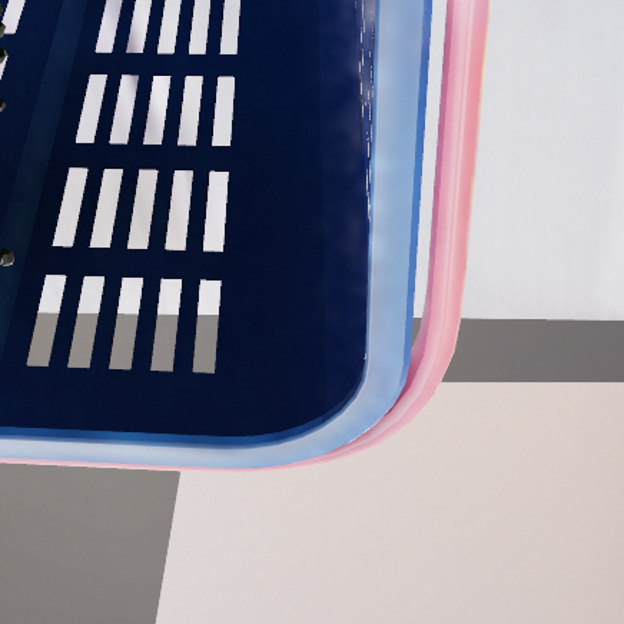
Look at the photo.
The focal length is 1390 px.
whether the spot at pixel (451, 75) is farther from the viewer than the spot at pixel (15, 168)
Return a boolean. -> False
So how far away from us is the spot at pixel (298, 362) in this picture, in cm? Just the number. -> 21.3
For this image, determine the depth of the spot at pixel (305, 65). [cm] Just the number. -> 25.3
Is the spot at pixel (329, 259) out past 11 cm from the camera? Return a boolean. -> True
Where along the depth axis is the spot at pixel (342, 52), counting from the camera, in cm? Just the number. -> 24.2
Distance from the spot at pixel (342, 52) to the spot at pixel (305, 65), in cm? Just the number. -> 1.3
Estimate how far from the lens the spot at pixel (259, 182) is. [cm] Just the number. -> 24.0
